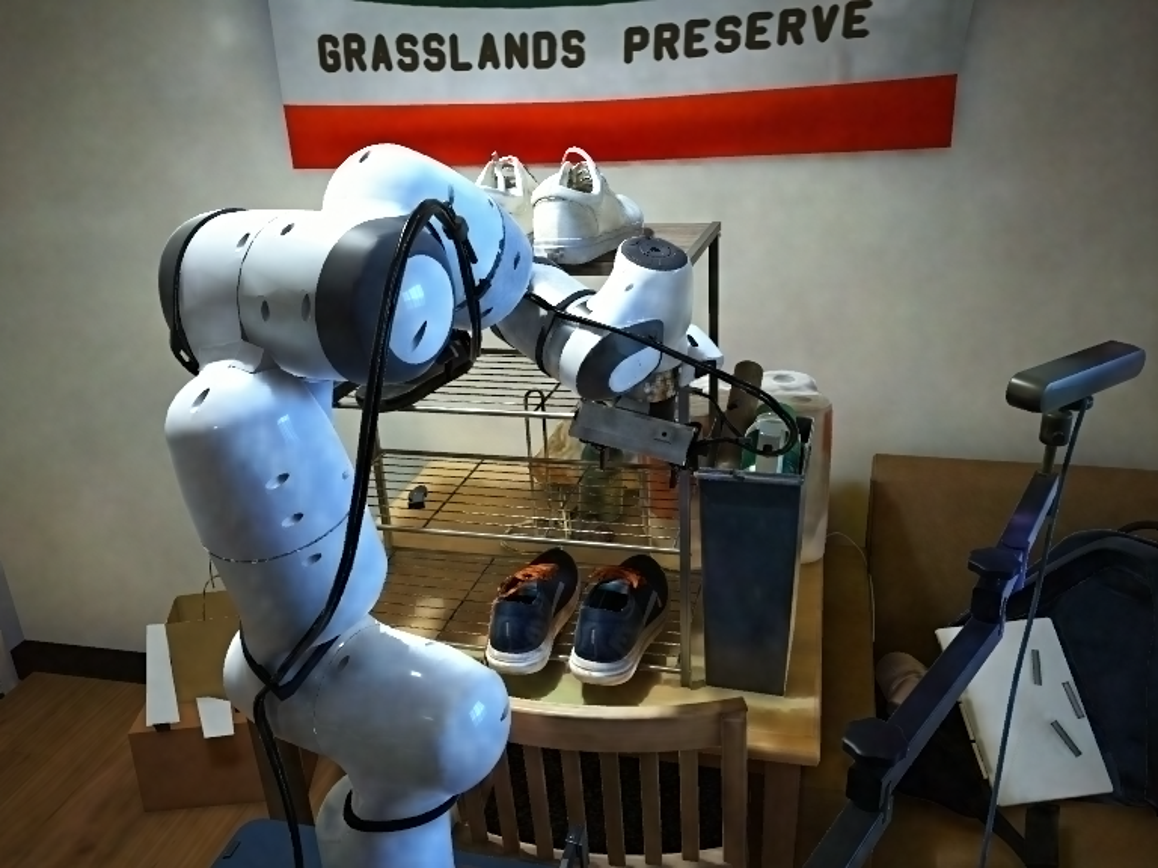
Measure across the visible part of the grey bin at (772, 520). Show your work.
Physical size ≈ 13.6 cm
Edges: (701, 546), (800, 556)
Size in the image = sqrt((800 - 701)^2 + (556 - 546)^2) = 100 px
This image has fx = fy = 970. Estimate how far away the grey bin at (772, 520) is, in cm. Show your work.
Distance = focal length * physical size / size in the image = 970 * 13.6 / 100 = 131.9 cm
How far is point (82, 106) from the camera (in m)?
2.156
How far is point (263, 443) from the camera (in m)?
0.591
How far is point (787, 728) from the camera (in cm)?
133.6
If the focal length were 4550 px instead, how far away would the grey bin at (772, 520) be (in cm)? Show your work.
Distance = focal length * physical size / size in the image = 4550 * 13.6 / 100 = 618.8 cm
